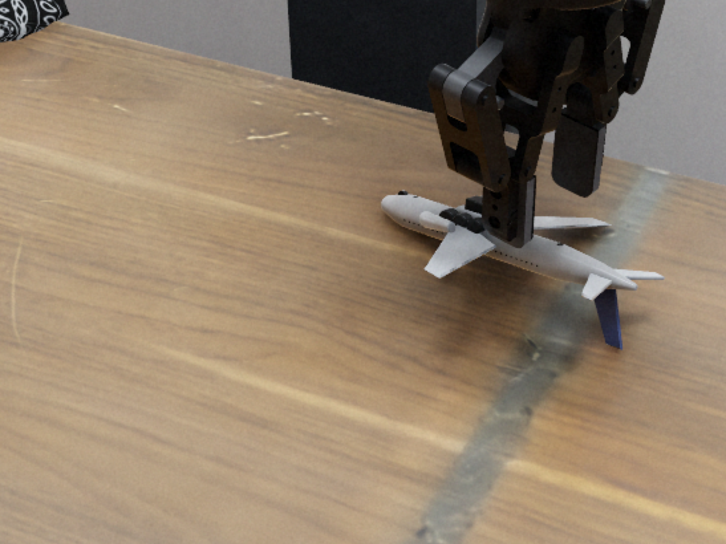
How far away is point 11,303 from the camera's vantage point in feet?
2.62

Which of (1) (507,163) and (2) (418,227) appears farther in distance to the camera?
(2) (418,227)

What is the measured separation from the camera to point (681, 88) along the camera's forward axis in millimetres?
1793

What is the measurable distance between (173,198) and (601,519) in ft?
0.94

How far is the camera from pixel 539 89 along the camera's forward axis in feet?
2.32

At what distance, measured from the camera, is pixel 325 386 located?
2.466 ft

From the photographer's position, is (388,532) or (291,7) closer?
(388,532)

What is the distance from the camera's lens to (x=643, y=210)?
84.2 cm

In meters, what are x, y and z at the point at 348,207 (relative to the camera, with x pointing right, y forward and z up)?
(-0.007, 0.849, 0.031)

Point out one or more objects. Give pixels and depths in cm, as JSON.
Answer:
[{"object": "toy airplane", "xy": [543, 251], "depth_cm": 77.3}]

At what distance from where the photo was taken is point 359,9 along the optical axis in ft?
3.90

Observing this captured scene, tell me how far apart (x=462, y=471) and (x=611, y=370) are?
0.291 ft

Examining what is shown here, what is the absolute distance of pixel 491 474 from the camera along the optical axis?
2.327 ft

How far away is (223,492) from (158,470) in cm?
3.0

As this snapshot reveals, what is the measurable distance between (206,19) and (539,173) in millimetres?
1199

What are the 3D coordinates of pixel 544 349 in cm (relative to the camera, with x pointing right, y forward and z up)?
(8.0, 76.7, -3.4)

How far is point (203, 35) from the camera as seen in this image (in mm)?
2027
